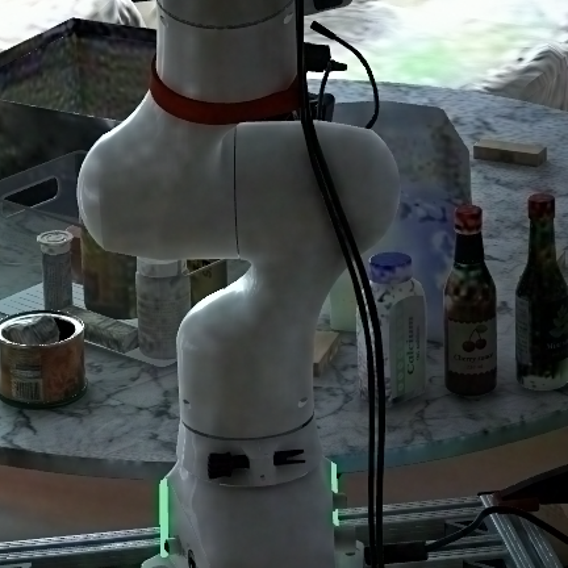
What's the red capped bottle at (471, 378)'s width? 5 centimeters.
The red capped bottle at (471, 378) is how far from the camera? 330 centimeters.
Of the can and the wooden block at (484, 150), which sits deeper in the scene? The wooden block.
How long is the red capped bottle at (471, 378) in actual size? 16 centimeters.
